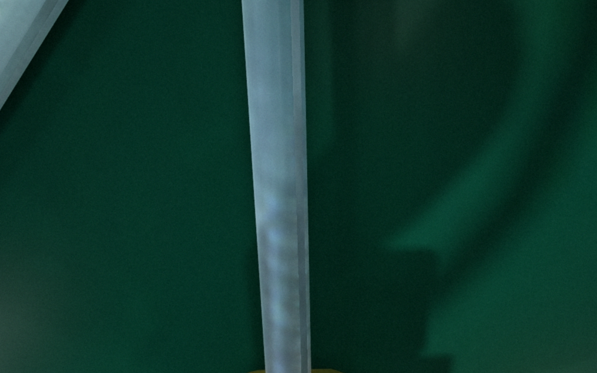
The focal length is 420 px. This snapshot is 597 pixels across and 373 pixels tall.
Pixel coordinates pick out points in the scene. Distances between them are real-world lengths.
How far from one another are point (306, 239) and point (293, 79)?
2.2 centimetres

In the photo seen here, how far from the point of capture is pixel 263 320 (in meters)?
0.063

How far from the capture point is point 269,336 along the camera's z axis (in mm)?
63

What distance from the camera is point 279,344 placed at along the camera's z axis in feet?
0.203

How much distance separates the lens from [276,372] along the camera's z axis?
6.4 centimetres

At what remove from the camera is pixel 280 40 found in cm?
4.8

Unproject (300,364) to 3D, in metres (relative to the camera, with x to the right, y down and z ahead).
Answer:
(0.000, 0.027, 0.064)

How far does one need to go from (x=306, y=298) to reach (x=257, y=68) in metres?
0.033

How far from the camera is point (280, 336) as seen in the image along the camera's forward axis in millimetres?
61

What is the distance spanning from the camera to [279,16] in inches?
1.86

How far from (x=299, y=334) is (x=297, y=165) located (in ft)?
0.085

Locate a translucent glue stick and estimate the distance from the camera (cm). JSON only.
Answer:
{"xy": [281, 299], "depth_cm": 5.9}

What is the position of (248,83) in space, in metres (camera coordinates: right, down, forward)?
(-0.006, -0.013, 0.052)

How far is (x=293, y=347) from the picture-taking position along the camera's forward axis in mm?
62
